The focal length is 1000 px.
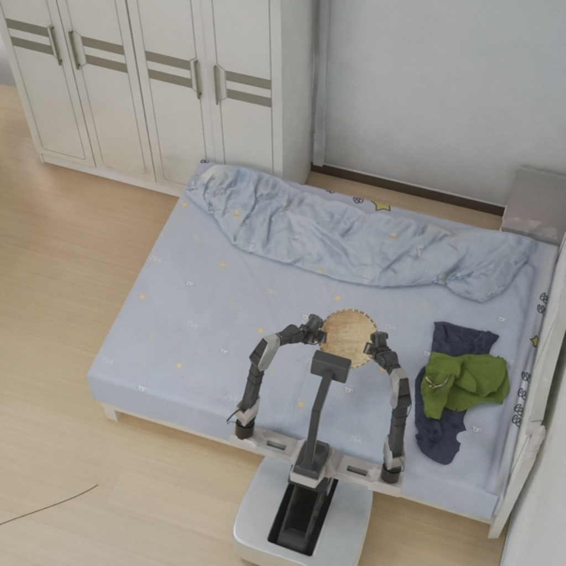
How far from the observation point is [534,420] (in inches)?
157.71

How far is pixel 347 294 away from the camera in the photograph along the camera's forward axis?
4.97 metres

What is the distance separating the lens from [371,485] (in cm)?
430.0

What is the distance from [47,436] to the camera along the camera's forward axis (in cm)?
501.8

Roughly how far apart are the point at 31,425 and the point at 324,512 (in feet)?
5.12

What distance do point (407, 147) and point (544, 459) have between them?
7.546ft

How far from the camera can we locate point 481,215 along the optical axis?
19.199 ft

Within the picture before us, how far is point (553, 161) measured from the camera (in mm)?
5397

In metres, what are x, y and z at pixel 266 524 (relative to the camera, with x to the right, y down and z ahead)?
(-0.075, 1.077, 4.459)

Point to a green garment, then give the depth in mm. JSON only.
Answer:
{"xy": [487, 372], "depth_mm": 4673}

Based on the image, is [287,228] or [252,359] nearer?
[252,359]

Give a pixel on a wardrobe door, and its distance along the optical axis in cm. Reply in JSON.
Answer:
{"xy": [121, 103], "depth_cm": 541.8}

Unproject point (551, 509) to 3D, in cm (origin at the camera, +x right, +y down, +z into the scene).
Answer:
(85.9, 72.7, 319.7)

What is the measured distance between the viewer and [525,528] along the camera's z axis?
388.9 centimetres

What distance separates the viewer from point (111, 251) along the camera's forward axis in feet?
18.77

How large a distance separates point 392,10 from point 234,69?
0.84 meters

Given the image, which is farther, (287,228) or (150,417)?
(287,228)

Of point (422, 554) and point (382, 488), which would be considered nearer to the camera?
point (382, 488)

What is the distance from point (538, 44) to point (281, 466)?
2375 millimetres

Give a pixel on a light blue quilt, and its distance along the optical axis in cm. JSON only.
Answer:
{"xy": [322, 242], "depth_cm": 513.1}
